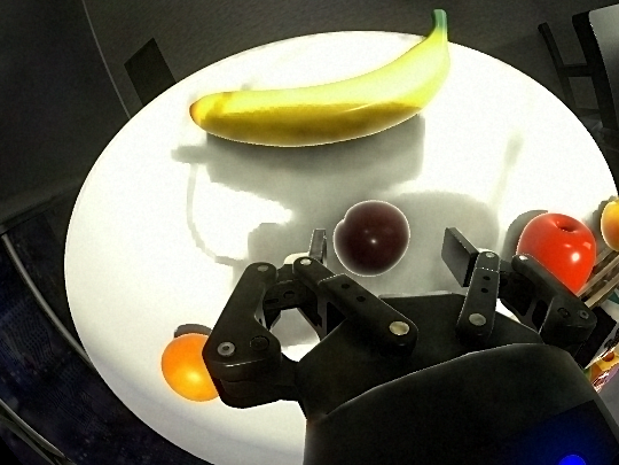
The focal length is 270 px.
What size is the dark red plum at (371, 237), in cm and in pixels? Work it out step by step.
True span: about 5.0 cm
Endpoints: (348, 269), (395, 206)
Span in pixels = sqrt((395 - 348)^2 + (269 - 206)^2) = 79 px
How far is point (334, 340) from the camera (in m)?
0.08
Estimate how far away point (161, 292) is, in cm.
23.0
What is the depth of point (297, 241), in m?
0.21
